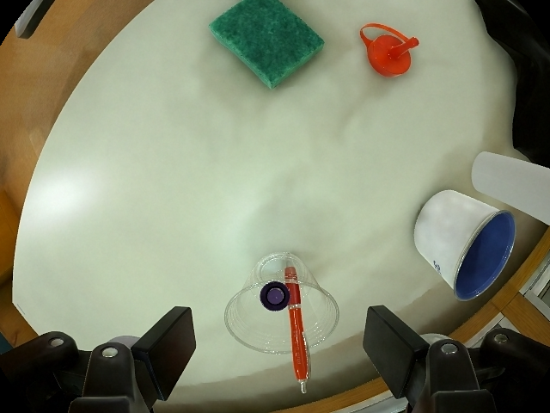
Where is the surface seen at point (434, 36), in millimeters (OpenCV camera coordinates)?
(175, -187, 143)

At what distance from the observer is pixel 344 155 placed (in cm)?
19.1

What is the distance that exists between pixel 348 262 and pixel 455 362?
8.05 inches

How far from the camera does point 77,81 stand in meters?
0.757

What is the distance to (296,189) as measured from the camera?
202 millimetres

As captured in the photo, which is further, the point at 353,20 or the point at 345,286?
the point at 345,286

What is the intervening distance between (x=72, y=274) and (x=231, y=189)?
33.4 cm

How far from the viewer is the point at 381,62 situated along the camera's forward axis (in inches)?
5.84

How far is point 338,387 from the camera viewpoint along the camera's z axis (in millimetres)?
338

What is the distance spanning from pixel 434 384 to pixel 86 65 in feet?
5.133

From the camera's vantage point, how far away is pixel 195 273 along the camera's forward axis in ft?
0.766

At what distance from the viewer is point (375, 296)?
0.247 m

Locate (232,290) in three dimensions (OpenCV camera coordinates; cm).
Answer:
(-5.0, 9.8, 24.1)

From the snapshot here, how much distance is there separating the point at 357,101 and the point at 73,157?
12.88 inches

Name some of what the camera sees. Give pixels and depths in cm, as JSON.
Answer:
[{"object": "white mug", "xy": [451, 228], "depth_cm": 15.2}, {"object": "green sponge", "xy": [252, 33], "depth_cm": 13.7}, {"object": "red pen", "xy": [301, 351], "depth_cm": 16.4}, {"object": "red lid", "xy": [397, 58], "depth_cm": 14.5}]

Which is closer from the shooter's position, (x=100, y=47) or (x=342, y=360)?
(x=342, y=360)

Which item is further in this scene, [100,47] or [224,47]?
[100,47]

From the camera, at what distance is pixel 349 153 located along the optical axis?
0.624 ft
